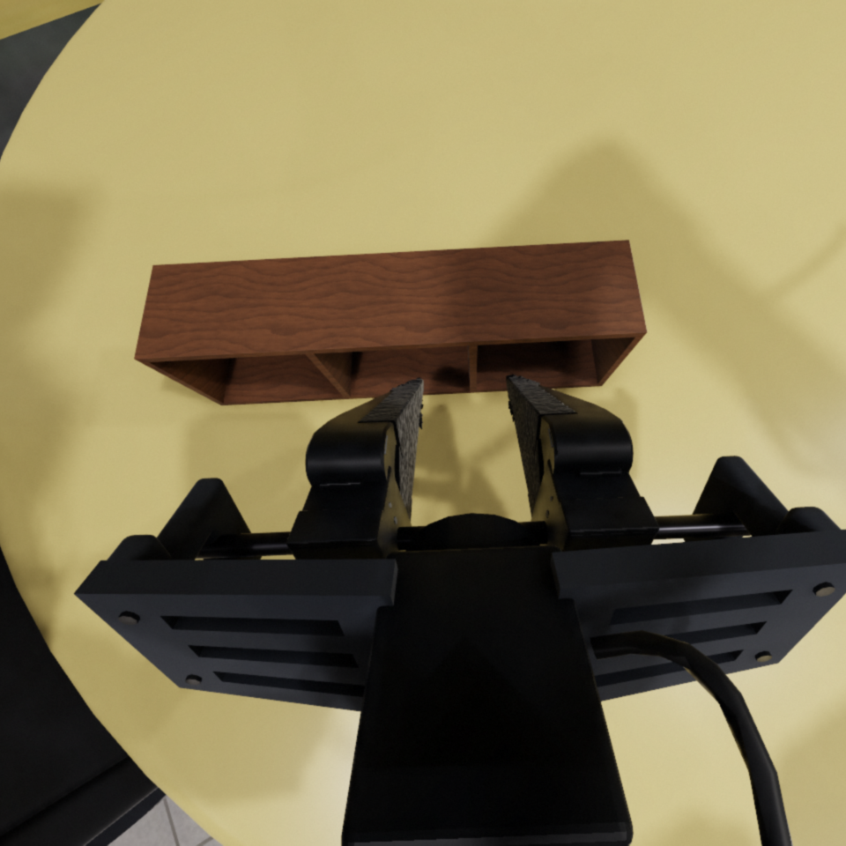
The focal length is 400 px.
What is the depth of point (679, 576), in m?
0.069
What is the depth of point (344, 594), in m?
0.067
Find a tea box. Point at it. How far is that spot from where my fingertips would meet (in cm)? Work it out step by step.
Where the fingertips would meet: at (464, 377), depth ≈ 18.1 cm
Tea box: at (293, 345), depth ≈ 18.8 cm
Ahead = object depth - fingertip depth = 18.8 - 18.1 = 0.7 cm
Right of the fingertips ≈ -8.0 cm
Down from the fingertips ≈ -1.6 cm
Distance = sqrt(ahead^2 + right^2 + down^2) = sqrt(0.7^2 + (-8.0)^2 + (-1.6)^2) = 8.2 cm
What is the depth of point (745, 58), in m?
0.329
